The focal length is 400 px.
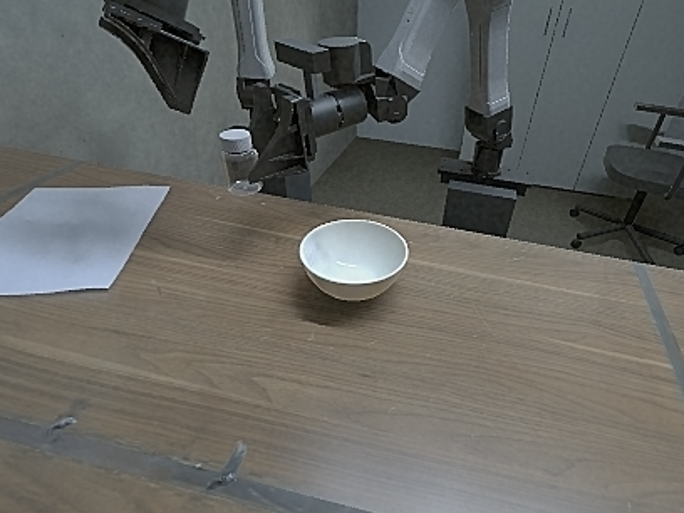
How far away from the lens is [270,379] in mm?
450

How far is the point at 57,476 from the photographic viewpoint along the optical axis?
38.5cm

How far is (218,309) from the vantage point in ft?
1.762

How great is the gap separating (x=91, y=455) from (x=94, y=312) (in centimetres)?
19.3

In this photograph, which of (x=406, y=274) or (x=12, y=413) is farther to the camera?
(x=406, y=274)

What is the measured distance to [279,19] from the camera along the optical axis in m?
1.873

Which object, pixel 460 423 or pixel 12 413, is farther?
pixel 12 413

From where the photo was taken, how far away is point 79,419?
42.7 cm

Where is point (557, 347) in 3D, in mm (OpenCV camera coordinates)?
(272, 112, 462)

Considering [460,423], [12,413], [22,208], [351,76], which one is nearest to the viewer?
[460,423]

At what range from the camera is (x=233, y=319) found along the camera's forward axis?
0.522 m

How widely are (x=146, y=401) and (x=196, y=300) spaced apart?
0.469 ft

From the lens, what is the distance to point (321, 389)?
0.436m

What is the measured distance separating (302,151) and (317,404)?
0.323 meters

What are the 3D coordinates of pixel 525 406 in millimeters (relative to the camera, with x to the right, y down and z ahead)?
(201, 158, 404)

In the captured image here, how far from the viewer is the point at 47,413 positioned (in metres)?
0.434

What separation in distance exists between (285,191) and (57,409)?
60.4cm
